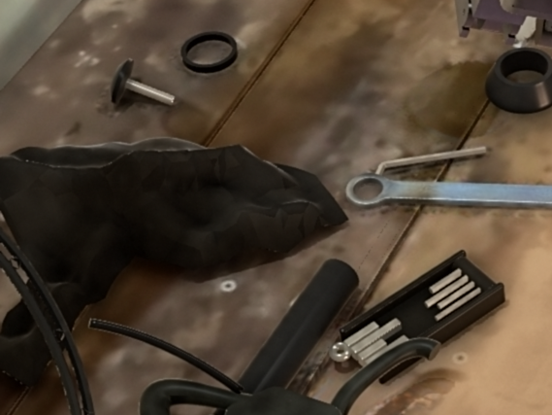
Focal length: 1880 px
Prompt: What's the camera's distance to the black rag seen at [212, 203]? Give it in cm. Number only.
Response: 102.9

Prompt: How wide is the black headset cover seen at [508, 97], so I know how far to open the claw? Give it in cm. Number only.
Response: 4.4

Prompt: Measure the multitool seen at [450, 313] to the silver combination wrench seen at [411, 189], straight line. Give it in cm. Number only.
Response: 9.9

Prompt: Compute the depth of the black headset cover seen at [508, 97] in camera coordinates. Give it in cm. Number only.
Response: 110.5

Prompt: How far off is the multitool from whoever took this picture? Give it in cm. Number only.
Response: 98.8

